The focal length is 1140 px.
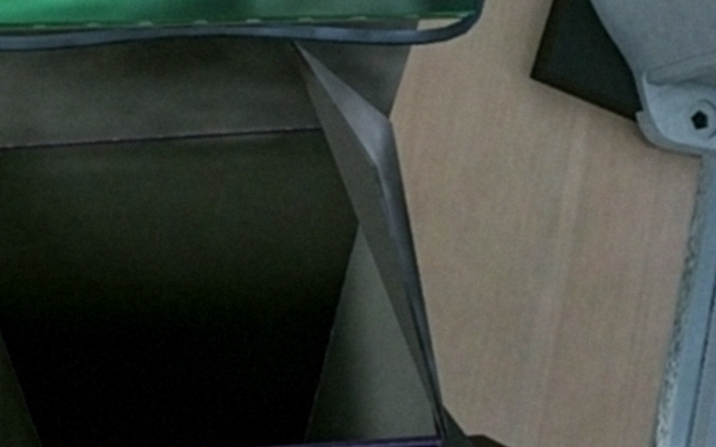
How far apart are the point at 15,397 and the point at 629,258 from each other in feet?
1.18

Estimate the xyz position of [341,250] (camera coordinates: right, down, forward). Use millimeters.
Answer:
(-3, 4, 169)

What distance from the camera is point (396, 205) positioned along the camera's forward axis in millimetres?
132

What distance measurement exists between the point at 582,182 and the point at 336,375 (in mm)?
328

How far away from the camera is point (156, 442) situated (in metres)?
0.23

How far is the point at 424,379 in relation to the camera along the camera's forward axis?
118mm

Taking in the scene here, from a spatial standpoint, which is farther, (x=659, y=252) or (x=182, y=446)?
(x=659, y=252)

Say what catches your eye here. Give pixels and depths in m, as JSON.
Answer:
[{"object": "purple box", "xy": [192, 349], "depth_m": 0.194}]

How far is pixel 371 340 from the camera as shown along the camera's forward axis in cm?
15.8

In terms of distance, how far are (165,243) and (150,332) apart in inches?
1.18

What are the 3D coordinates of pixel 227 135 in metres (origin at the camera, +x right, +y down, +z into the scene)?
(-0.016, -0.011, 0.138)

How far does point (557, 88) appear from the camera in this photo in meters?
0.50

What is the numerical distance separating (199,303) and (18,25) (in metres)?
0.09

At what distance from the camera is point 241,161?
0.474 feet

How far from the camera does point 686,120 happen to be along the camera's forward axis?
501mm

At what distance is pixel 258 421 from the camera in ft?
0.75
